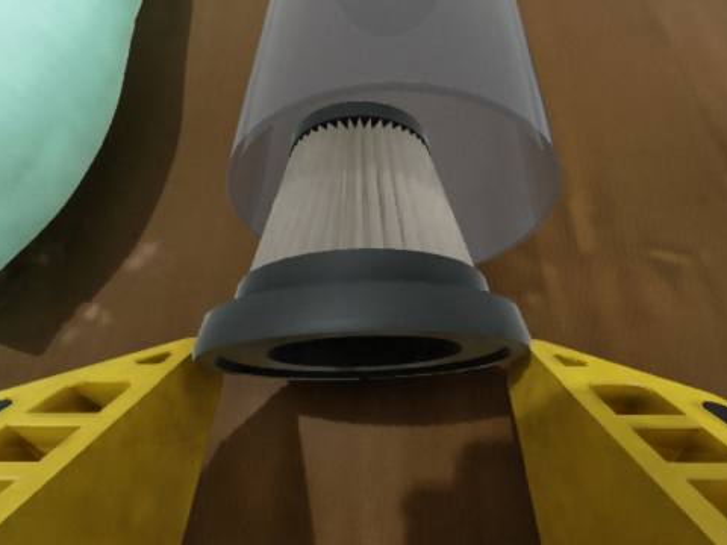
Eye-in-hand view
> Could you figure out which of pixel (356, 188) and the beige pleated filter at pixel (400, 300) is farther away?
pixel (356, 188)
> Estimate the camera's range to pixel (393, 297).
6.1cm
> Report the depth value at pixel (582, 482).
6.5cm
